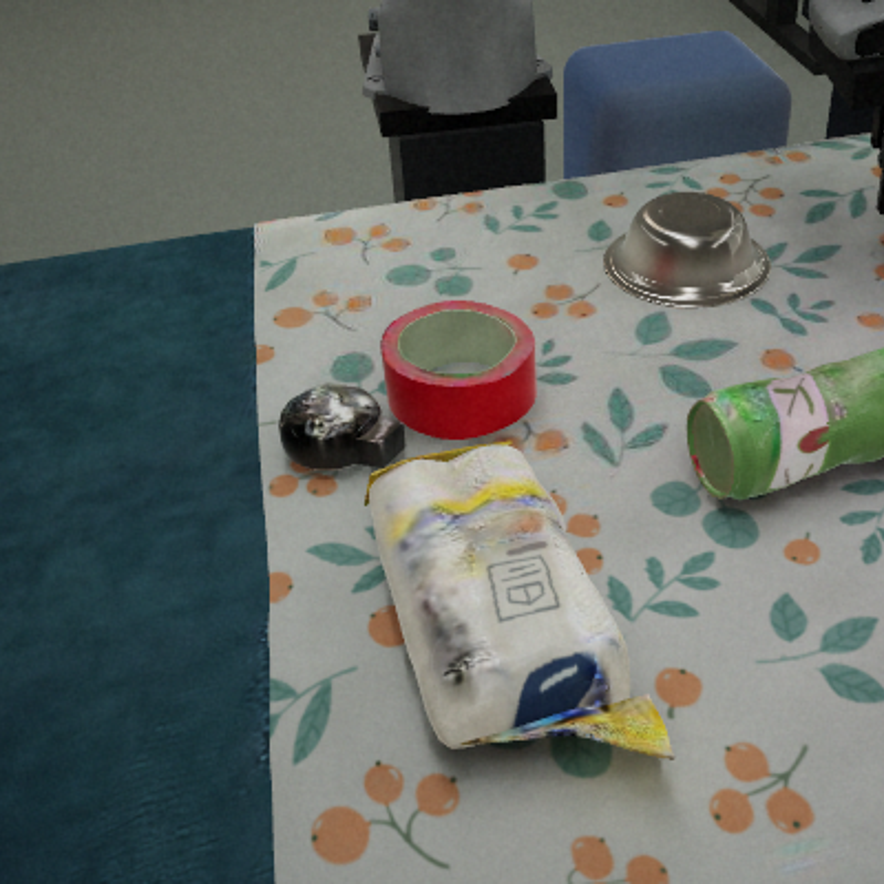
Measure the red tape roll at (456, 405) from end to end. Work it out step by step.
Physical size ≈ 9.7 cm
Opposite edges: (384, 374), (534, 364)
Apparent size = √((534 − 384)² + (374 − 364)²) = 150 px
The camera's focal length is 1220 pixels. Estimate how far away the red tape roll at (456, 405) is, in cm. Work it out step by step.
Depth = focal length × physical size ÷ apparent size = 1220 × 9.7 ÷ 150 = 78.9 cm
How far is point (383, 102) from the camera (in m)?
1.151
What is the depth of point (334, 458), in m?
0.756
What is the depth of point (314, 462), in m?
0.758
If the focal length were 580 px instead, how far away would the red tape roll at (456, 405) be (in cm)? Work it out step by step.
Depth = focal length × physical size ÷ apparent size = 580 × 9.7 ÷ 150 = 37.5 cm
